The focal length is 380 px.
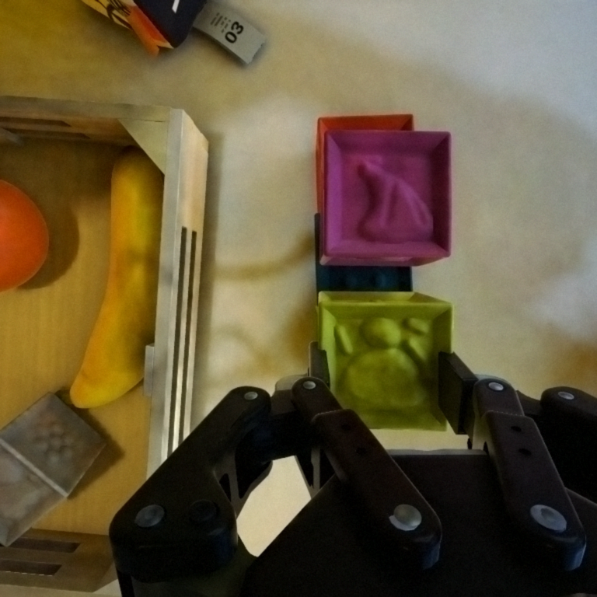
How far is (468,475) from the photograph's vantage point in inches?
3.40

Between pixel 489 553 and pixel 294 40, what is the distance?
11.72 inches

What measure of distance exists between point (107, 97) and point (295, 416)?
26.8 cm

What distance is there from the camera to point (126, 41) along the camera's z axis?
0.264 meters

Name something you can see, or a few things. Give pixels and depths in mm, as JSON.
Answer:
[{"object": "magenta block", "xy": [378, 214], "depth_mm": 162}, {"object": "gray brown block", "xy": [55, 438], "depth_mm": 242}]

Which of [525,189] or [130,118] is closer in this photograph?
[130,118]

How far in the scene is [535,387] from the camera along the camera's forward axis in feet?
0.889

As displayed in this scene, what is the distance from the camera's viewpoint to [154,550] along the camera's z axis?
69 millimetres

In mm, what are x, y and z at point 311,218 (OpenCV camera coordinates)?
(9, -56, 268)

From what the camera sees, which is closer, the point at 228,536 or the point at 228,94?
the point at 228,536

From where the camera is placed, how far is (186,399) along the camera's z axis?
26.5cm

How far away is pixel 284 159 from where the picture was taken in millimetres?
266

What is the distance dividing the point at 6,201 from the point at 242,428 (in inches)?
8.28

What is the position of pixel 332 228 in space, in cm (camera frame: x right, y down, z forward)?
(1.4, -3.0, 16.2)

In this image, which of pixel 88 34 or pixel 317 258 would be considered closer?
pixel 317 258

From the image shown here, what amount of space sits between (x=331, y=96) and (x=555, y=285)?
206 mm

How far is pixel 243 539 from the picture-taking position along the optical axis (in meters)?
0.283

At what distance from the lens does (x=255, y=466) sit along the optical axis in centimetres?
11.9
